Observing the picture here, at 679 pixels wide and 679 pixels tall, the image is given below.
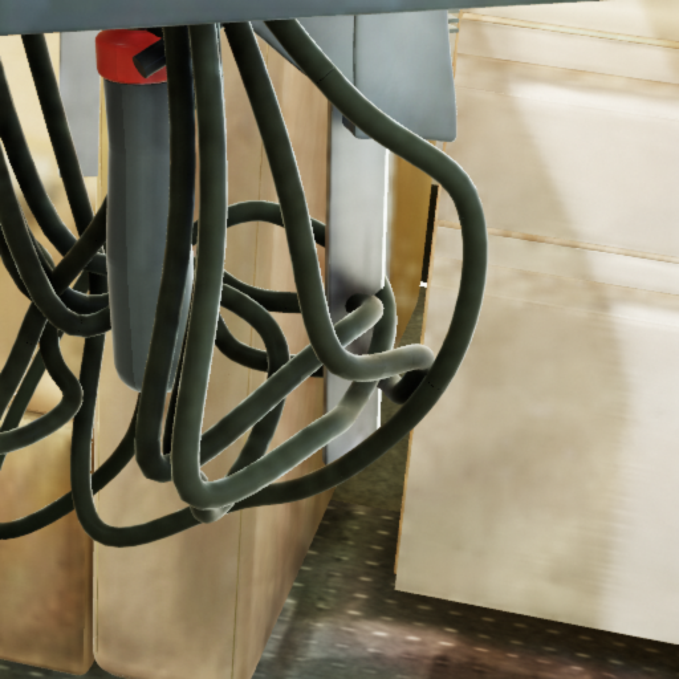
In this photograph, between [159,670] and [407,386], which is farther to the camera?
[159,670]

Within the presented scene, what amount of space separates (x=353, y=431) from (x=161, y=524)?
7.4 cm

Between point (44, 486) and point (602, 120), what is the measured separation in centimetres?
43.4

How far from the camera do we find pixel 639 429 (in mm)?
1084

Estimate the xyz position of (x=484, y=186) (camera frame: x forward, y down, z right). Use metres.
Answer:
(1.029, -0.100, 0.095)

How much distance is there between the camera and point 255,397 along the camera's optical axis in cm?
41.7

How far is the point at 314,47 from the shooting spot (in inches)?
15.39

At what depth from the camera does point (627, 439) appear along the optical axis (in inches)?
42.88

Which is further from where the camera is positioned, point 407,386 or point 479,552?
point 479,552

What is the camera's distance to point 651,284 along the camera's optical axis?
3.395 ft

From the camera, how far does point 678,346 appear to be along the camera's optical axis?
3.446ft

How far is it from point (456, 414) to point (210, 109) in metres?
0.742

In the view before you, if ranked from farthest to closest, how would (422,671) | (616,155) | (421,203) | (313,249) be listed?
(421,203) > (422,671) > (616,155) > (313,249)

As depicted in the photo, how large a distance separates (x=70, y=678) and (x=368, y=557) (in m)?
0.293

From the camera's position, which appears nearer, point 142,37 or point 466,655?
point 142,37

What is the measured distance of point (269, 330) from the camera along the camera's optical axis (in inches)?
19.07

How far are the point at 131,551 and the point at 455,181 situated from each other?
2.233 ft

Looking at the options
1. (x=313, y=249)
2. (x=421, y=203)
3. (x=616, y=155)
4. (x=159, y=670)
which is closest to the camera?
(x=313, y=249)

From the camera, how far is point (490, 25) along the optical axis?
3.221 feet

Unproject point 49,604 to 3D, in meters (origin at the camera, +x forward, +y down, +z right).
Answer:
(1.080, 0.182, -0.199)

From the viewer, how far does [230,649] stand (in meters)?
1.056

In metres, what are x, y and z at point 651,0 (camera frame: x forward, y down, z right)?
(0.954, -0.206, 0.190)
